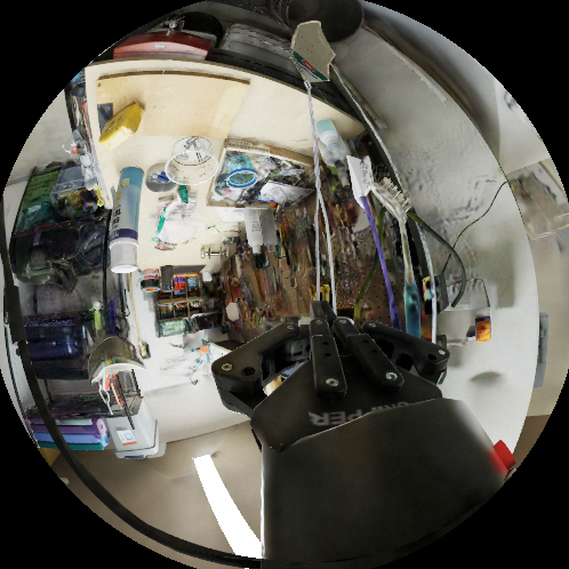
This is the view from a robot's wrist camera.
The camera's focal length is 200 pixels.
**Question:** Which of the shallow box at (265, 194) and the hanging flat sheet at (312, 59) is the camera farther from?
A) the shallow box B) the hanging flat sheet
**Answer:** A) the shallow box

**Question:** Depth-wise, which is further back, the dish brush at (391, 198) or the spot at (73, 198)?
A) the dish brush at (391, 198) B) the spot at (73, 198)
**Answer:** B) the spot at (73, 198)

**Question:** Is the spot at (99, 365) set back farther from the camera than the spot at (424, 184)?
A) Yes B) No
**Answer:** A) Yes

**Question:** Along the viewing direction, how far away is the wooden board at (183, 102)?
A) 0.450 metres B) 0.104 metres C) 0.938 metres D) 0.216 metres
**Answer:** D) 0.216 metres

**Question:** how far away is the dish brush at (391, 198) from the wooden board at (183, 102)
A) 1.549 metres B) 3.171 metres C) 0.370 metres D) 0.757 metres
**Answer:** C) 0.370 metres

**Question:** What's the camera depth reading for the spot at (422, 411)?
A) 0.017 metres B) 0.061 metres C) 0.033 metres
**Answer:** C) 0.033 metres

